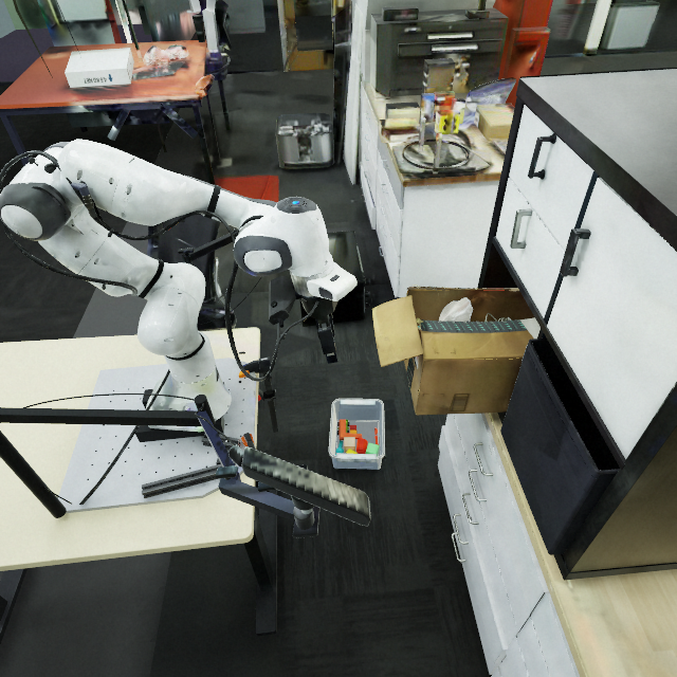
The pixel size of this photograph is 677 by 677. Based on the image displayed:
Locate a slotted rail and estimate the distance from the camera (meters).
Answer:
(200, 474), 1.223 meters

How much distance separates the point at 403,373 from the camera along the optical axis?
2654 mm

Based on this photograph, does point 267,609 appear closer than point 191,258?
No

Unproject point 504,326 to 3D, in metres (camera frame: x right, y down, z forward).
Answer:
(0.408, -0.030, 1.224)

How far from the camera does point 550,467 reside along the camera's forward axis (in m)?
1.00

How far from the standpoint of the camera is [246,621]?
5.889 feet

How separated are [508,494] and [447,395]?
29.2 cm

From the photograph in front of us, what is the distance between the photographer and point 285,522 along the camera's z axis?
206.5 cm

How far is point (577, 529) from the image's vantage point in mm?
968

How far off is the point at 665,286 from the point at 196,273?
91.2 cm

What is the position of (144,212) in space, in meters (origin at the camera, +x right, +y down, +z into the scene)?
(-0.337, -0.220, 0.864)

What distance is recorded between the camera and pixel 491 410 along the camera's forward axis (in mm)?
1315

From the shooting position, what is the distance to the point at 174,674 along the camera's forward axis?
168.2cm

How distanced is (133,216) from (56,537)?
0.79 m

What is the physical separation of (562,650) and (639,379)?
2.065ft

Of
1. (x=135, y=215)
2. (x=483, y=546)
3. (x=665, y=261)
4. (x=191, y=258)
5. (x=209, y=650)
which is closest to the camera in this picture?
(x=665, y=261)

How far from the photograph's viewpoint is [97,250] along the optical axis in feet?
3.21

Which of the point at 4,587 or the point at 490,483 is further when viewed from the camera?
the point at 4,587

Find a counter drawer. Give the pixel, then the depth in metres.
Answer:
[508,507], 1.262 metres
